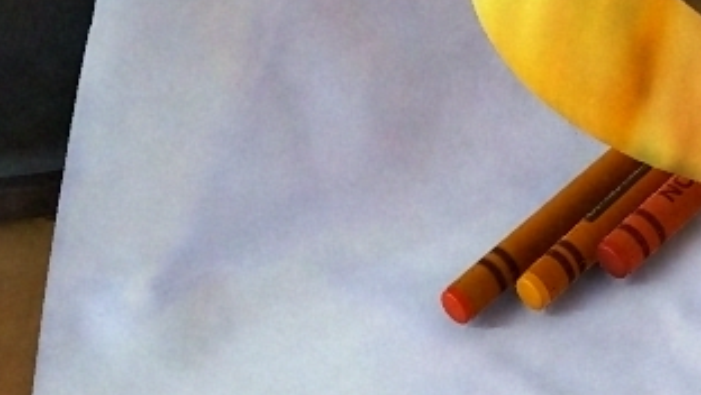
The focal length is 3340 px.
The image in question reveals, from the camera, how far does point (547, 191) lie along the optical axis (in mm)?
772

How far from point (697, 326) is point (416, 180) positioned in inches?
2.99

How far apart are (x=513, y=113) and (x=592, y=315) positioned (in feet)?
0.20

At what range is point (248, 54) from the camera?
2.485ft

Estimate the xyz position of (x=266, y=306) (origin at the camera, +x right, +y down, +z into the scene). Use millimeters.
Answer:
(-19, 24, 747)

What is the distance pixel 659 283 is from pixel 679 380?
3.1 centimetres

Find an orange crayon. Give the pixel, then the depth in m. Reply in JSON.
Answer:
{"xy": [569, 259], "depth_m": 0.743}

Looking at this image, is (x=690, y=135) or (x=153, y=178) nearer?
(x=690, y=135)

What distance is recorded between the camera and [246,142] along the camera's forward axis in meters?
0.76

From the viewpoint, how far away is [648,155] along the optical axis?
49.0 centimetres

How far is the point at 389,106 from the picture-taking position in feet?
2.53

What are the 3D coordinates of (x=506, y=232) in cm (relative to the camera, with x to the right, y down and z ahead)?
(3.6, 0.8, 76.3)

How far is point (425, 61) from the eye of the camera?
0.78 m

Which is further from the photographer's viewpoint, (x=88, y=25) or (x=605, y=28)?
(x=88, y=25)

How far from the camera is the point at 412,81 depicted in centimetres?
77.4

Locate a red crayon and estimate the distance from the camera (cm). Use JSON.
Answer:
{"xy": [623, 250], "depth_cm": 74.4}

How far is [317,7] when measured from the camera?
766mm
